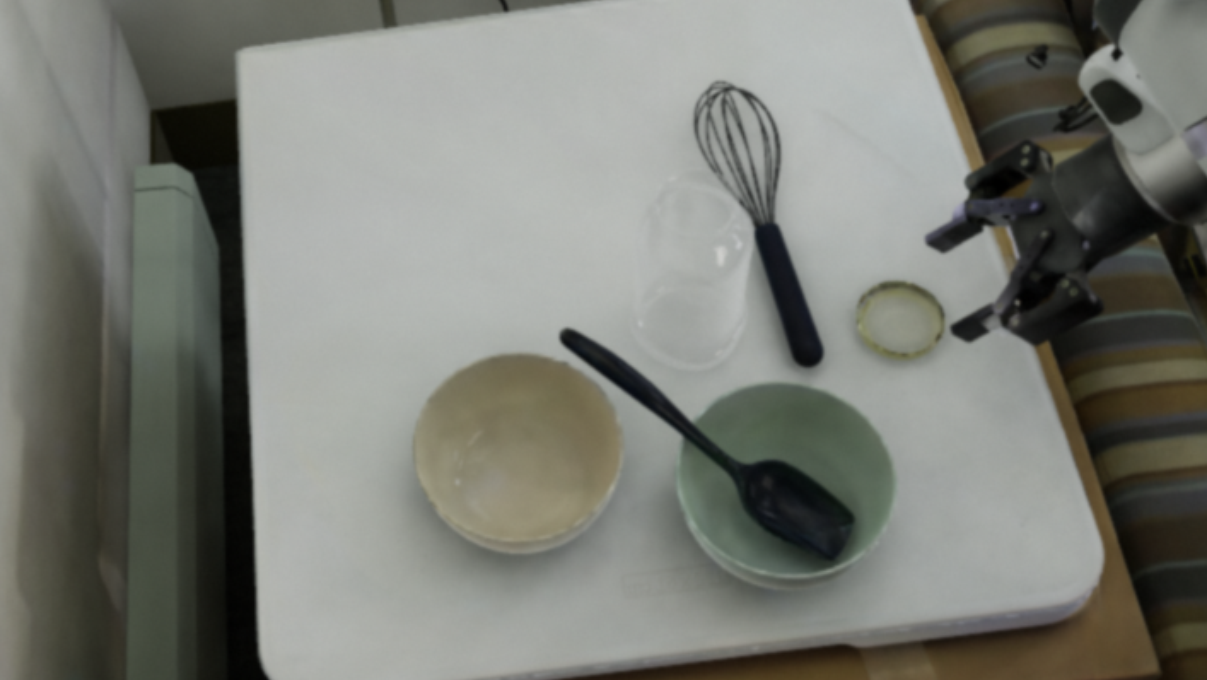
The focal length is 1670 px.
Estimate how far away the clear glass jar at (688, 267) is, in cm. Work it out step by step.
True size ≈ 8.1 cm
Edges: (635, 263), (747, 273)
Size in pixels = sqrt((747 - 635)^2 + (273 - 263)^2) = 112 px
Distance = focal length * true size / size in pixels = 1670 * 8.1 / 112 = 120.8 cm
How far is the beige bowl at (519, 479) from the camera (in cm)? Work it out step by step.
True size ≈ 15.2 cm
Edges: (446, 522), (591, 377)
Size in pixels = sqrt((591 - 446)^2 + (522 - 377)^2) = 205 px
Distance = focal length * true size / size in pixels = 1670 * 15.2 / 205 = 123.8 cm
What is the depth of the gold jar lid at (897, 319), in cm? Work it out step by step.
True size ≈ 6.7 cm
Edges: (859, 300), (940, 341)
Size in pixels = sqrt((940 - 859)^2 + (341 - 300)^2) = 91 px
Distance = focal length * true size / size in pixels = 1670 * 6.7 / 91 = 123.0 cm
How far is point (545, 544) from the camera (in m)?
1.144
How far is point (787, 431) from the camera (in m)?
1.212
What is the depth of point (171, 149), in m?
2.267
